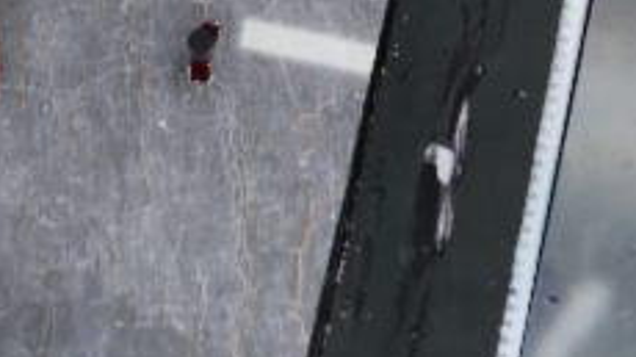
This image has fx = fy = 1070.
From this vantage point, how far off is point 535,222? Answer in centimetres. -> ~71.9 cm
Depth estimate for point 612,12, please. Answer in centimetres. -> ~72.9 cm
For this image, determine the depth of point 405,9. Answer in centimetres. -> ~71.4 cm
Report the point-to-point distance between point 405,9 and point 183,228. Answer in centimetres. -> ~20.6 cm
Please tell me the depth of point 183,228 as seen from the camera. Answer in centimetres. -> ~69.3 cm
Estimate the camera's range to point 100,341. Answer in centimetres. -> ~68.4 cm
